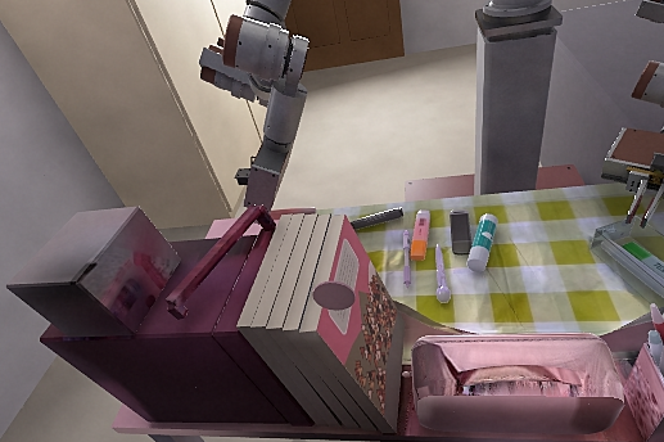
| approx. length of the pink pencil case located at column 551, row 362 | 20.6 cm |
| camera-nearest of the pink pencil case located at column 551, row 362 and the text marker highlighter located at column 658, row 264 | the pink pencil case |
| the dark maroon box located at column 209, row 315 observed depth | 43.2 cm |
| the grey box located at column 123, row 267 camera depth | 42.6 cm |
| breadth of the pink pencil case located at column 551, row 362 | 10.8 cm |
